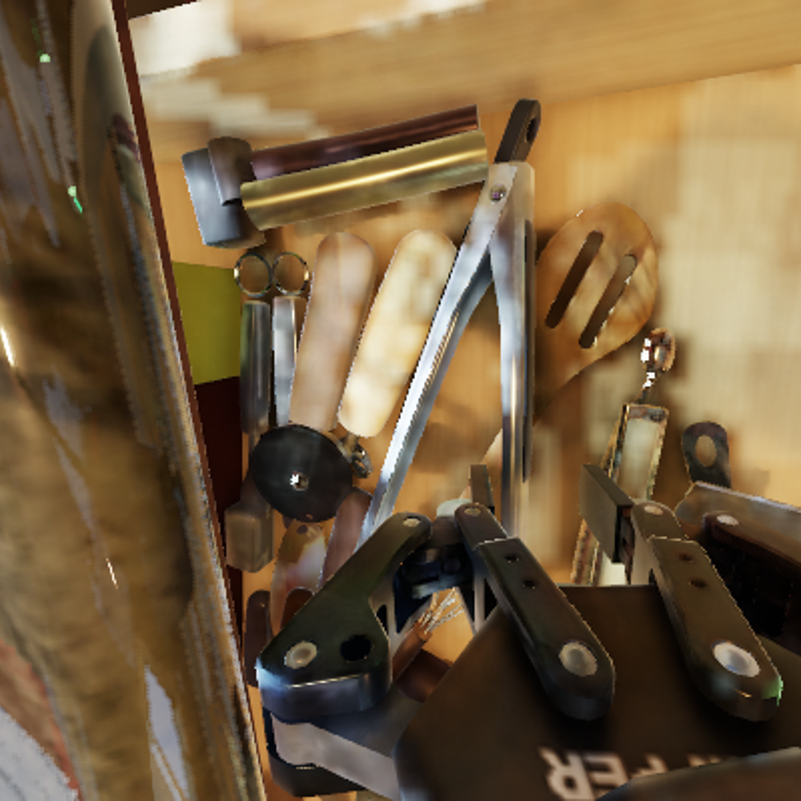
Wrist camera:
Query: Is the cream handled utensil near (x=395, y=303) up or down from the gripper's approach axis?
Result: up
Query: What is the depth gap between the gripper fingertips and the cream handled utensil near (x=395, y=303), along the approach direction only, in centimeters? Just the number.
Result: 3.9
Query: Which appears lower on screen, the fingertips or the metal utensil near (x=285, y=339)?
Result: the fingertips
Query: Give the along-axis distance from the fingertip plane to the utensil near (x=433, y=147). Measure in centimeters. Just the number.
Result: 2.2
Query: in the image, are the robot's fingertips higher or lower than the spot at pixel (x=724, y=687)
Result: higher
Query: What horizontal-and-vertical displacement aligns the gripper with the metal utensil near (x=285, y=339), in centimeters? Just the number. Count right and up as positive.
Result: [-12.5, +5.7]
